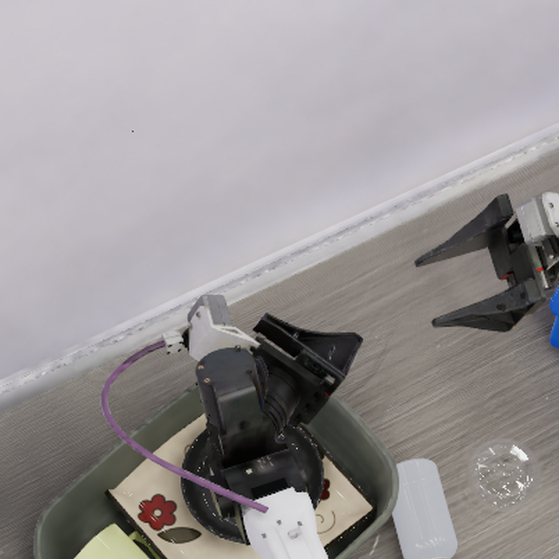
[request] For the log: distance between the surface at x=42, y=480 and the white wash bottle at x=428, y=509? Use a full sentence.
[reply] The direct distance between the surface at x=42, y=480 and the white wash bottle at x=428, y=509 works out to 42 cm.
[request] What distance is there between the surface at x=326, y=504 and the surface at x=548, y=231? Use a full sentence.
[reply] Measured point to point, the surface at x=326, y=504 and the surface at x=548, y=231 are 47 cm apart.
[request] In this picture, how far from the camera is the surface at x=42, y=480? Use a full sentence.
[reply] Along the camera's viewing axis, the surface at x=42, y=480 is 263 cm out.
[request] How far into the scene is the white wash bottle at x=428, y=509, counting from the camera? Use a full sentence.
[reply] The white wash bottle at x=428, y=509 lies at roughly 254 cm from the camera.
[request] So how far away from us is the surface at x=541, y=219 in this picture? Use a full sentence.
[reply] The surface at x=541, y=219 lies at roughly 229 cm from the camera.
